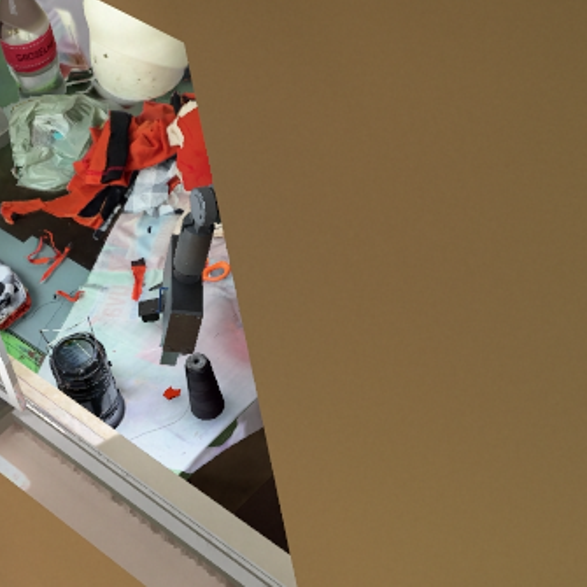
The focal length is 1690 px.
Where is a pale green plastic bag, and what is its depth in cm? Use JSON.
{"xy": [46, 162], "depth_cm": 288.3}
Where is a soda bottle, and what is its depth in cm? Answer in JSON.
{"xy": [35, 46], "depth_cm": 291.6}
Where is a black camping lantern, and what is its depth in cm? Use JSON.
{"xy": [88, 388], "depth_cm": 244.6}
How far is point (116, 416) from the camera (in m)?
2.517
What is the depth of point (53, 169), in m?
2.878
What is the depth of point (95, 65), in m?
2.971
